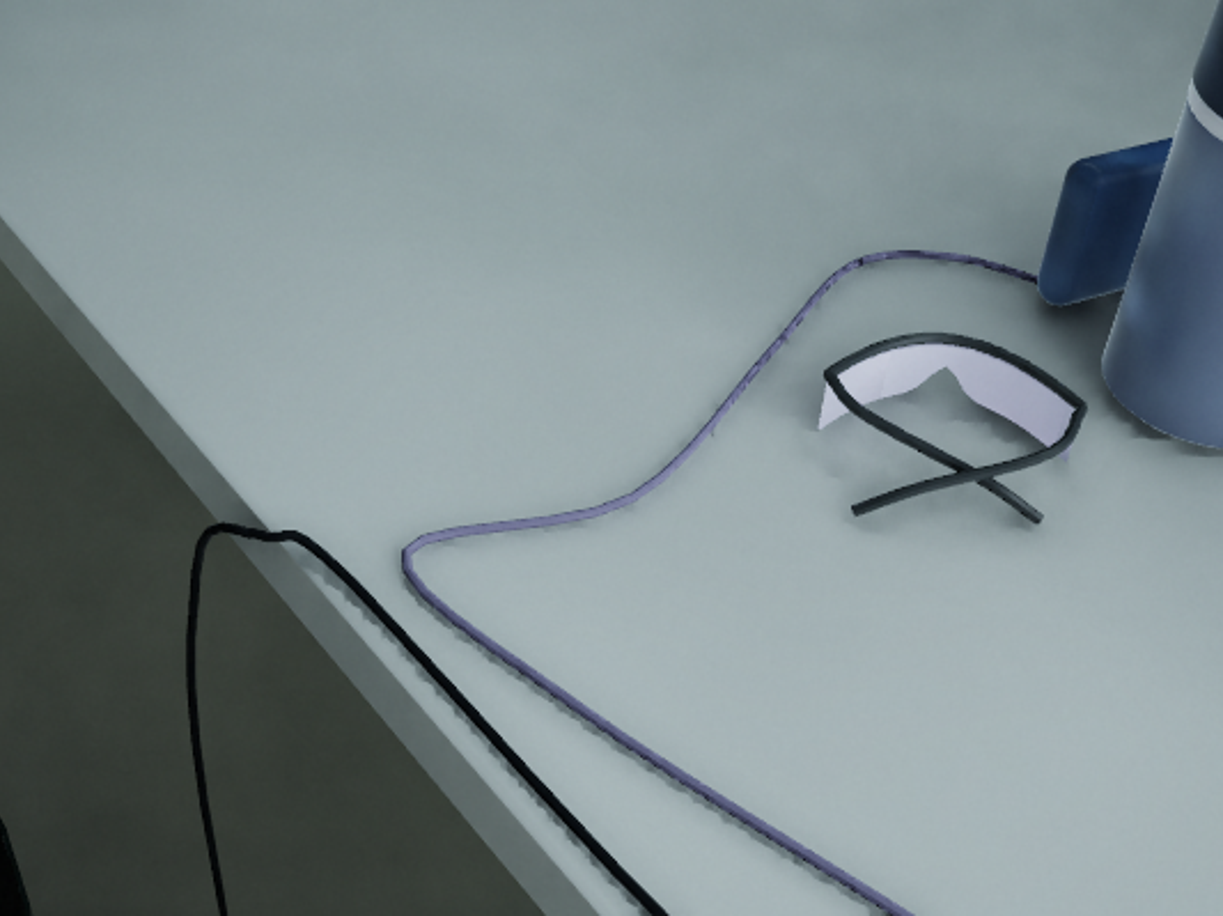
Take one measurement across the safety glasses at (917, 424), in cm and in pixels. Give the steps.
Actual size ~ 8.5 cm
Edges: (819, 420), (1078, 433)
Size in pixels = sqrt((1078 - 819)**2 + (433 - 420)**2) = 259 px
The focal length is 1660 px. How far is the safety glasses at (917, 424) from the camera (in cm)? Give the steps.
Distance from the camera = focal length * actual size / size in pixels = 1660 * 8.5 / 259 = 54.5 cm
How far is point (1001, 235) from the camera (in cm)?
67.1
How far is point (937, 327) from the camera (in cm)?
61.6
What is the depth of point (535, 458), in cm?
53.8
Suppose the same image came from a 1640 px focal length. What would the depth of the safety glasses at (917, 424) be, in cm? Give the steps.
Distance from the camera = focal length * actual size / size in pixels = 1640 * 8.5 / 259 = 53.8 cm
